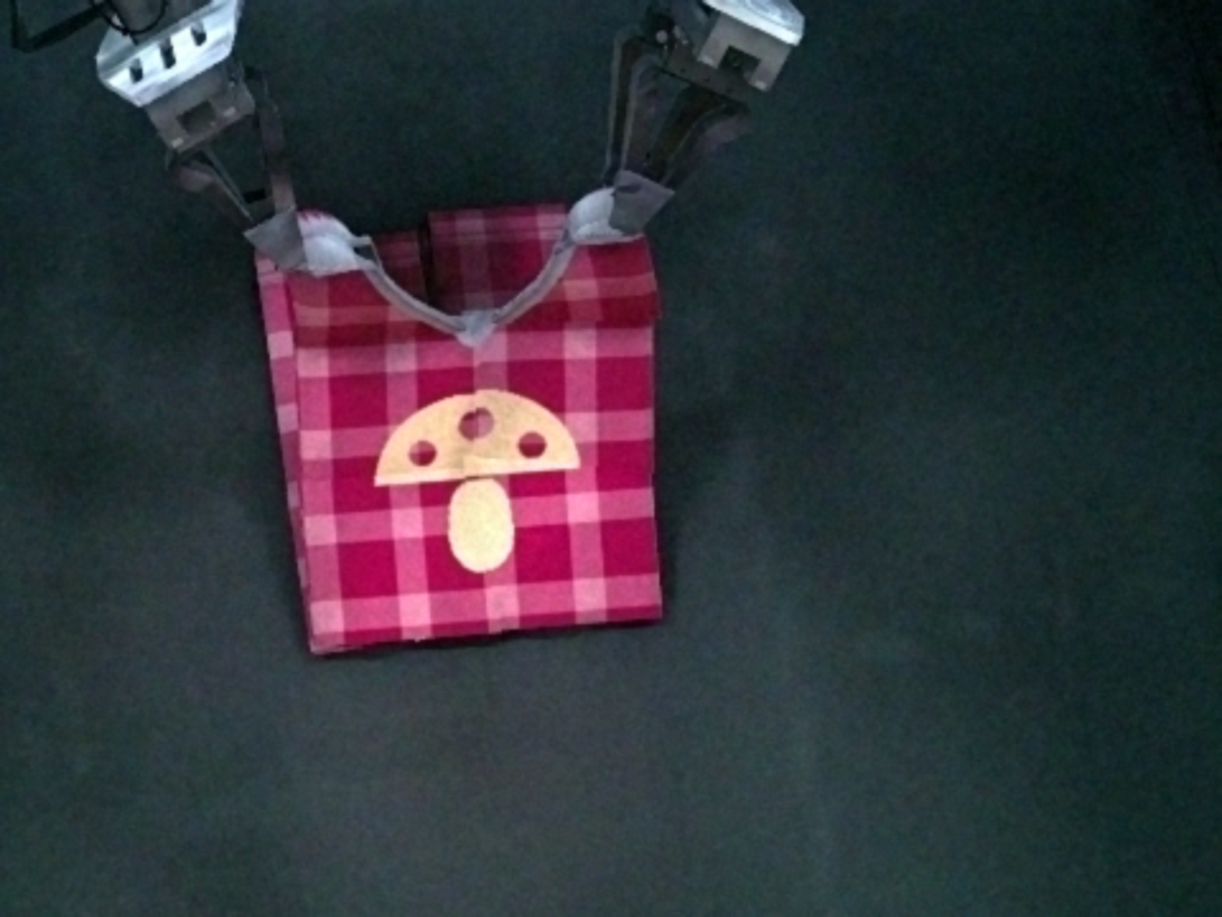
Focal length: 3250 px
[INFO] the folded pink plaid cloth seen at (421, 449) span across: 0.18 meters
